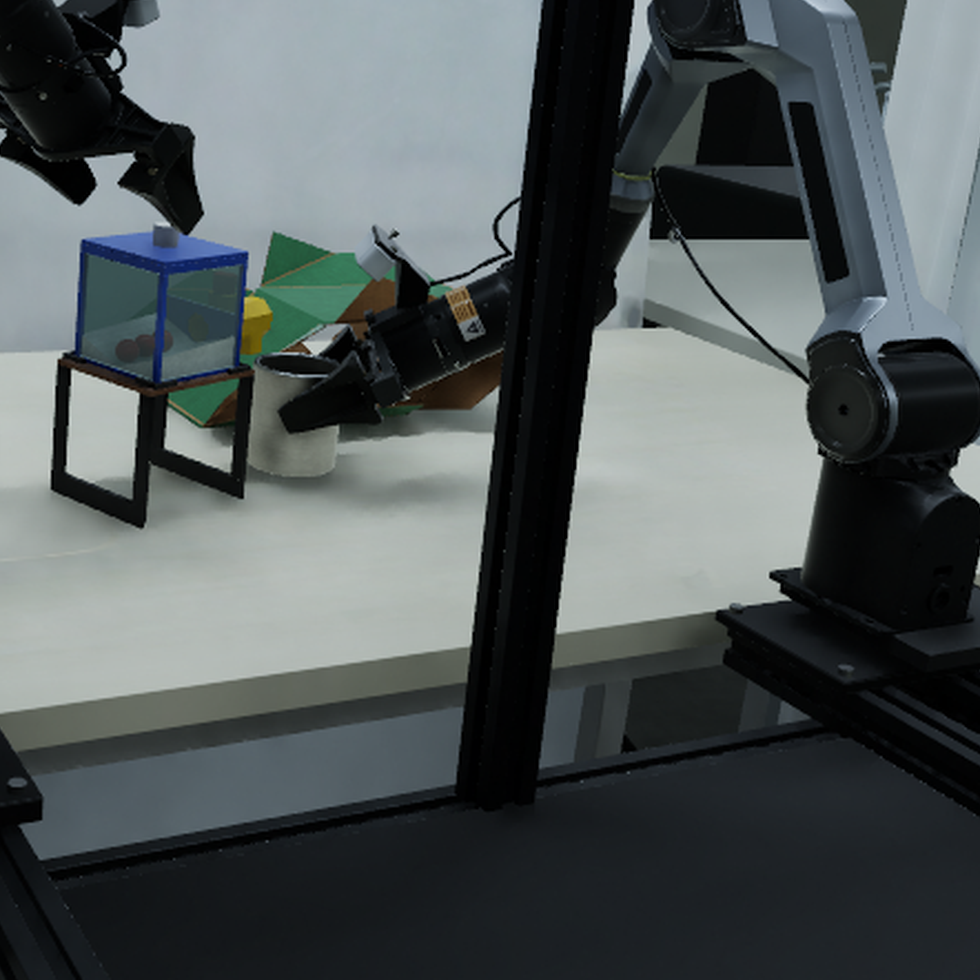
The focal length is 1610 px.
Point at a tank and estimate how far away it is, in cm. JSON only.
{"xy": [198, 302], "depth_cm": 111.5}
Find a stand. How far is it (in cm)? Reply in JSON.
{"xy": [65, 484], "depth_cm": 116.7}
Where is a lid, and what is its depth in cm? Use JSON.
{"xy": [156, 247], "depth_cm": 112.7}
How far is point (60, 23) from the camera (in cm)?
98.6
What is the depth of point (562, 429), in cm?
77.7
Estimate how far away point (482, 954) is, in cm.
70.4
